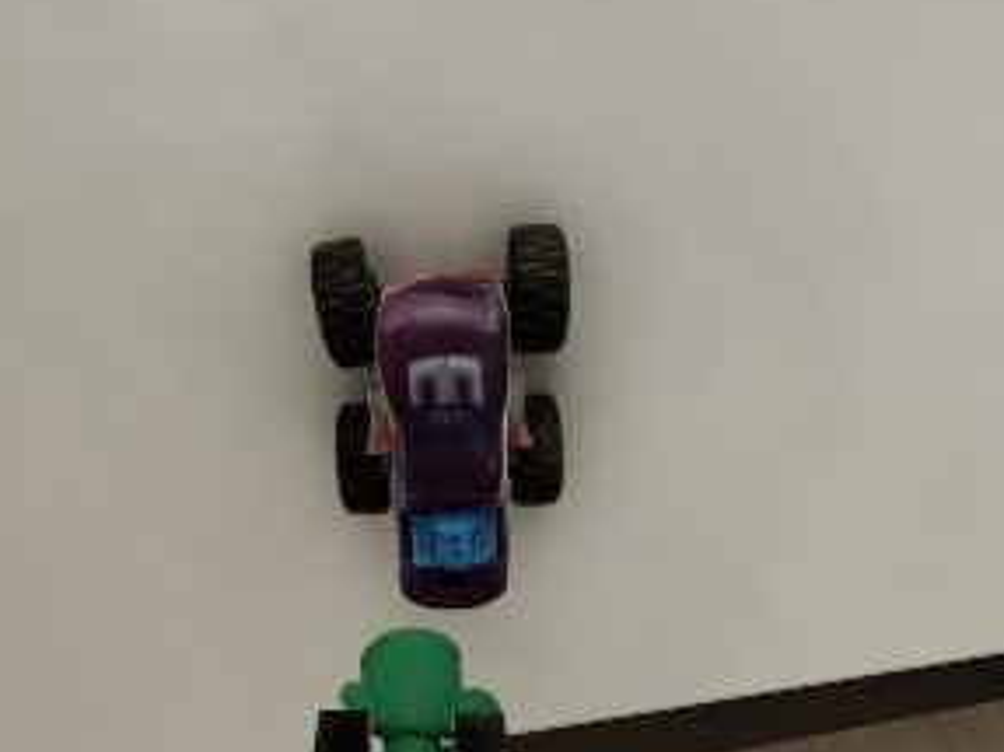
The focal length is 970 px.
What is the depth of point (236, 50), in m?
0.194
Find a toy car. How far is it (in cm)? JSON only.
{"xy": [456, 438], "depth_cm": 19.2}
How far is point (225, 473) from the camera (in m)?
0.254
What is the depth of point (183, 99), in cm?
19.9
